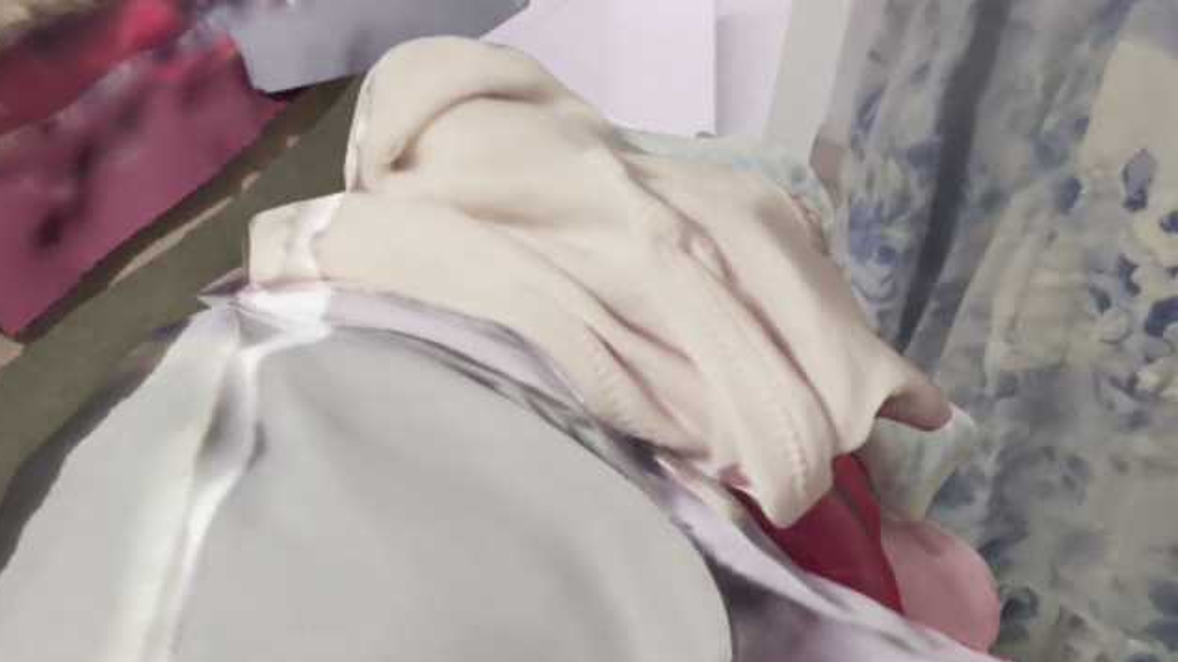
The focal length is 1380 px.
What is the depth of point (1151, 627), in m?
1.576
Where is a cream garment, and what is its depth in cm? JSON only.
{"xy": [734, 370], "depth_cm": 26.7}
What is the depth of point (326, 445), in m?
0.229
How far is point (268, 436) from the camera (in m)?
0.233
